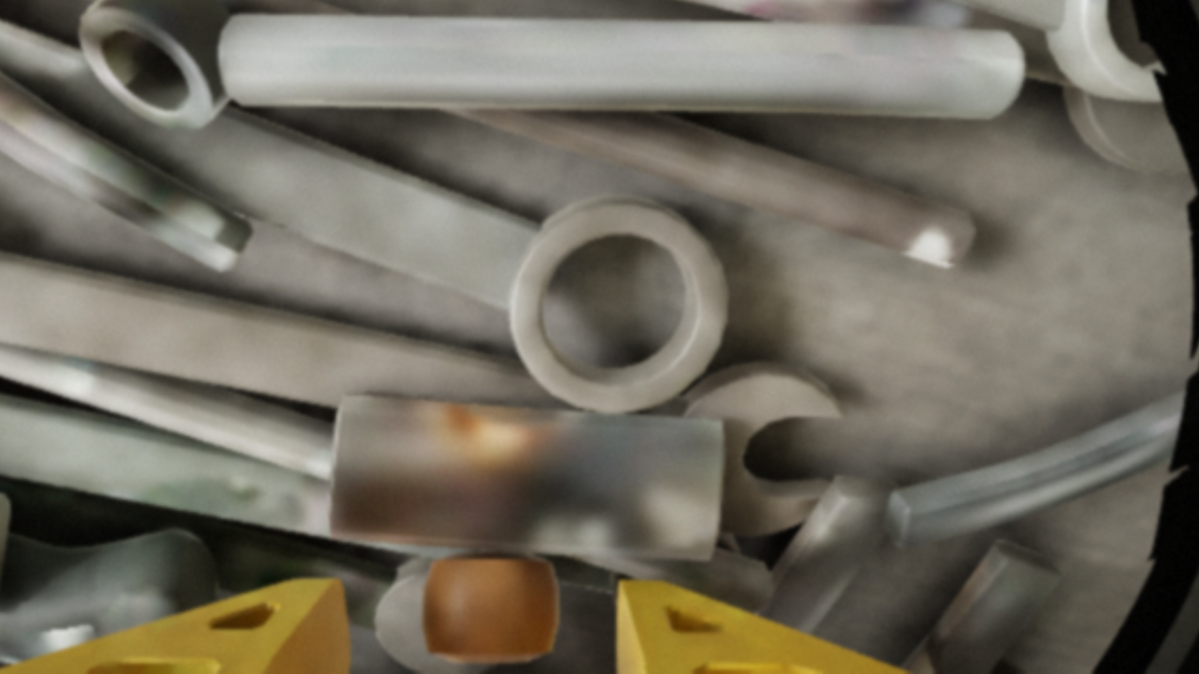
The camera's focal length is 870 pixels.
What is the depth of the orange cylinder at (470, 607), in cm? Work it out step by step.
True size ≈ 1.5 cm
Endpoints: (423, 607), (558, 607)
Size in the image = 558 - 423 = 135 px
Distance = focal length * true size / size in the image = 870 * 1.5 / 135 = 9.7 cm
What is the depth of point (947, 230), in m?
0.092
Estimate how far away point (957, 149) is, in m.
0.095
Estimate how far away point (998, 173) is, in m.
0.096
